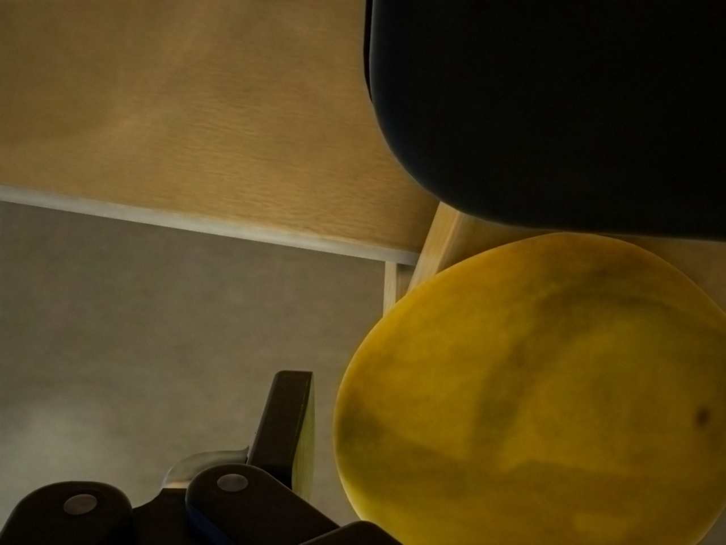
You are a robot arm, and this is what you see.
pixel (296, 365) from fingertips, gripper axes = left 2.7 in / down 2.5 in / forward 6.4 in
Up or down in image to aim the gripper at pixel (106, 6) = up
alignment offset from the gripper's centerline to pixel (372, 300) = left 1.5 in / down 1.9 in
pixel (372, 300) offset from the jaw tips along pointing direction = 7.7 in
